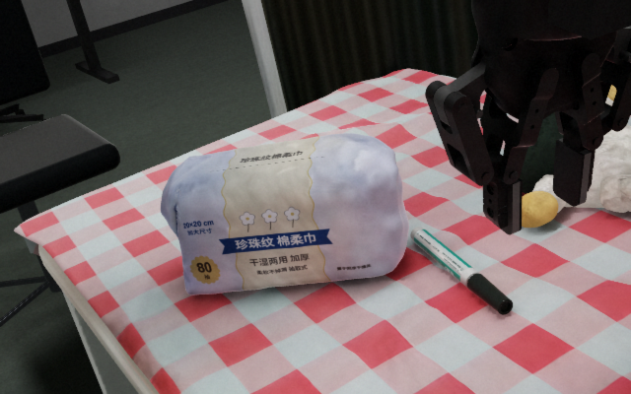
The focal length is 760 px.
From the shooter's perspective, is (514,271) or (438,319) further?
(514,271)

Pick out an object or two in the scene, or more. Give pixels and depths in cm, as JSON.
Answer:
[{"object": "marker pen", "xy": [422, 239], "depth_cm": 68.8}, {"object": "black cylinder", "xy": [492, 298], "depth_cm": 59.0}]

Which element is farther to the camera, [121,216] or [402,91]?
[402,91]

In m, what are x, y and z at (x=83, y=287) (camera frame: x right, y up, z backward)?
(-0.232, -0.090, -0.760)

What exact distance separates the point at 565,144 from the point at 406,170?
0.413 meters

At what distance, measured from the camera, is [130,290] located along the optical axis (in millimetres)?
733

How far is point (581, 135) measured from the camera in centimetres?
43.0

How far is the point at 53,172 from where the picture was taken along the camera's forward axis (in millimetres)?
1832

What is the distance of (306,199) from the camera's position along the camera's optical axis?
2.098 feet

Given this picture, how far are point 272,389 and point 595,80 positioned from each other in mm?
316

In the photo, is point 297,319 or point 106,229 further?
point 106,229

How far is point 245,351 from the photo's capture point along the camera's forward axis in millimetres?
610

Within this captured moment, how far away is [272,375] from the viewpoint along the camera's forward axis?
0.576 meters

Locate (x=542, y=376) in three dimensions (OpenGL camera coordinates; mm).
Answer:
(156, -123, -520)

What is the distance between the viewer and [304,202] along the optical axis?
0.639m

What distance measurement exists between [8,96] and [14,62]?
0.096 m

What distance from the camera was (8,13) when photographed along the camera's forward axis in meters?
2.094

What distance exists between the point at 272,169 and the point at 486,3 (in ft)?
1.041
